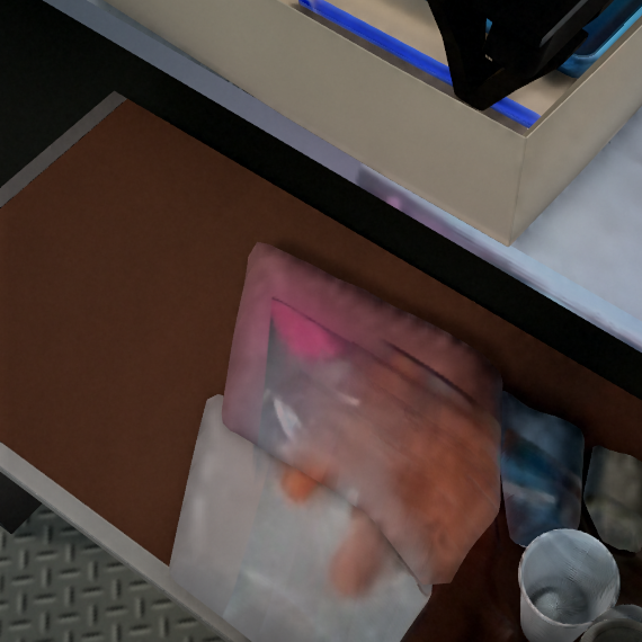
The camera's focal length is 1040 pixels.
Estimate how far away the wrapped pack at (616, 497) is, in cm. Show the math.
Physical size ≈ 7.8 cm
Edge pixels: (608, 543), (625, 454)
Size in the image = √((625 - 608)² + (543 - 454)²) = 91 px
Depth = focal length · physical size / size in the image = 1040 · 7.8 / 91 = 89.1 cm
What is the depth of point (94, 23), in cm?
48.6
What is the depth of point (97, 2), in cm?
47.5
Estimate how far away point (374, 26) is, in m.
0.467
